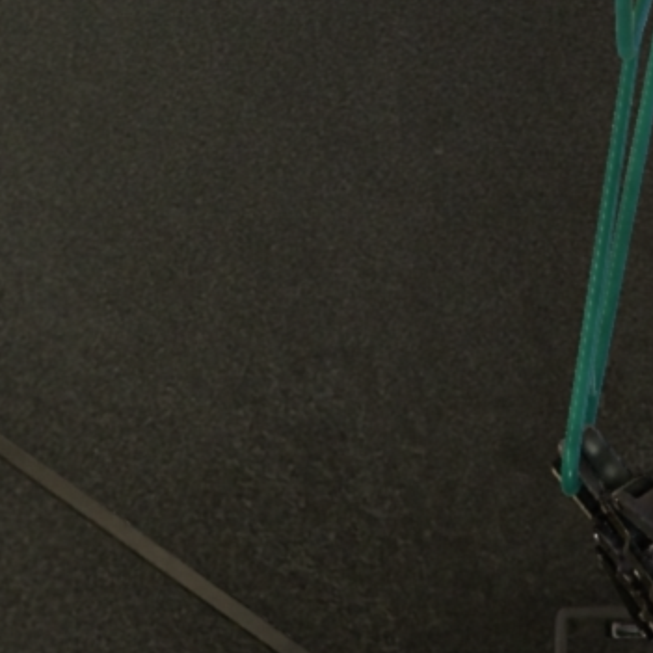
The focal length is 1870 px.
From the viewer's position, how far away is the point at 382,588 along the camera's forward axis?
7.936 ft

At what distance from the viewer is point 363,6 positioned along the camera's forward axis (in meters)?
2.864

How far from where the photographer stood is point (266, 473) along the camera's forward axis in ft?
8.263

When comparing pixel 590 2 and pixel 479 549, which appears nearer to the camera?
pixel 479 549

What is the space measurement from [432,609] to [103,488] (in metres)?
0.485

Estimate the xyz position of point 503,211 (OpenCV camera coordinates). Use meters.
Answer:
(0.248, -0.162, 2.662)

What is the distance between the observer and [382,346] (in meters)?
2.586

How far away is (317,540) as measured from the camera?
8.080ft

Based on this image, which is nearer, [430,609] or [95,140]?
[430,609]

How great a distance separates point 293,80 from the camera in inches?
110.92

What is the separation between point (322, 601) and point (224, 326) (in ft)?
1.442

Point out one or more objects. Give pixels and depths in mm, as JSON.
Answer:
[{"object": "green hanger", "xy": [598, 279], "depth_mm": 940}]

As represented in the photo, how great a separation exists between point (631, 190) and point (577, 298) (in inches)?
61.03

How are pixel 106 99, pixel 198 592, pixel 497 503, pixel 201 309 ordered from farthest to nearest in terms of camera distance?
pixel 106 99, pixel 201 309, pixel 497 503, pixel 198 592

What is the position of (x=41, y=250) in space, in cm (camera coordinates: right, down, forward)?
(-41.6, -11.2, 273.7)

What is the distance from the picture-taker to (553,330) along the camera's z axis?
256.3cm

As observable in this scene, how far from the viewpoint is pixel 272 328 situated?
262.3 centimetres

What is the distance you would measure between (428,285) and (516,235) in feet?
0.468
